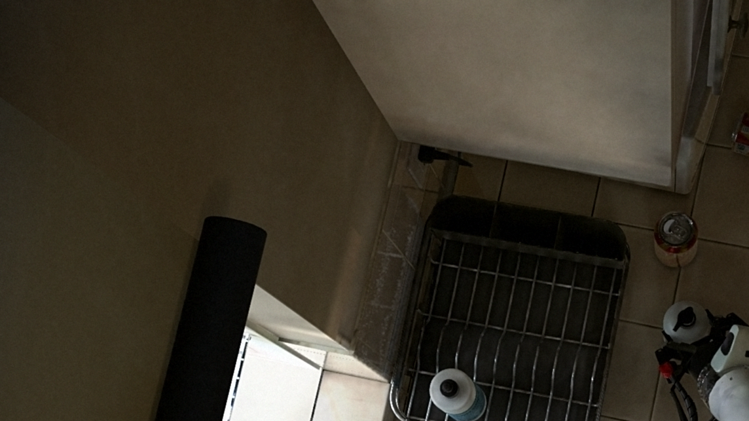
longest side of the utensil holder	0.30 m
